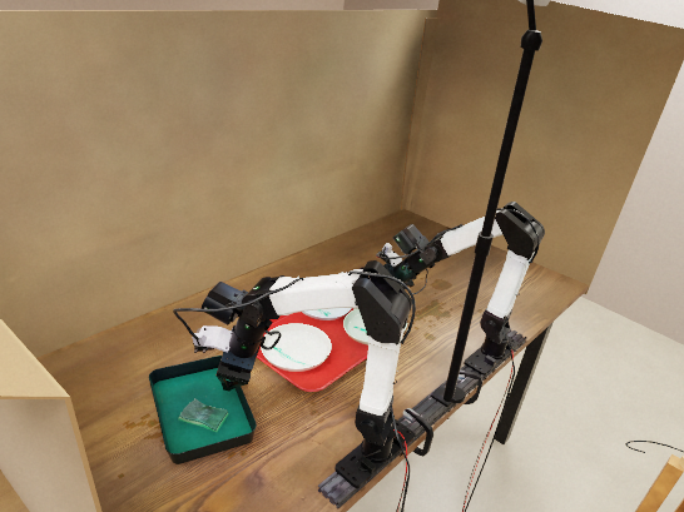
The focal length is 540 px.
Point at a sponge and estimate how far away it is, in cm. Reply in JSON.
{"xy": [197, 413], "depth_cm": 120.5}
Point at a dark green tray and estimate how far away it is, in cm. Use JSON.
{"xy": [173, 388], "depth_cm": 127.5}
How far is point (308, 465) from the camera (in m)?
1.168
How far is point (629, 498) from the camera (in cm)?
213.1
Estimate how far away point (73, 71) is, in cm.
109.9
